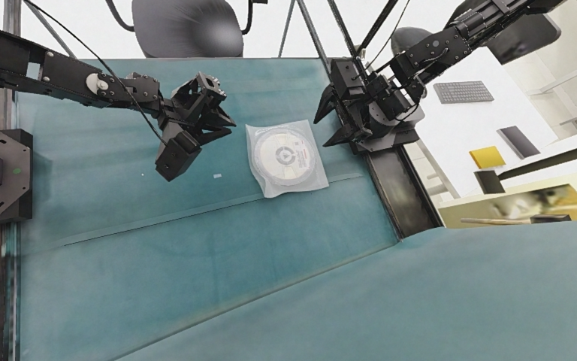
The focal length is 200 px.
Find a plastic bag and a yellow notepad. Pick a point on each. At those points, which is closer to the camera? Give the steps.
Plastic bag: pixel (299, 163), depth ≈ 58.1 cm
Yellow notepad: pixel (486, 157), depth ≈ 84.8 cm
Compare the depths: 58.1 < 84.8
Closer to the camera: plastic bag
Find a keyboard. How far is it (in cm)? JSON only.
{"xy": [476, 89], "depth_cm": 98.6}
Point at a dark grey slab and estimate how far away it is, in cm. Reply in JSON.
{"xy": [518, 138], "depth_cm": 94.6}
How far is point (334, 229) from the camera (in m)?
0.56
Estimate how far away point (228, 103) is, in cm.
59.9
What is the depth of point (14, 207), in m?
0.37
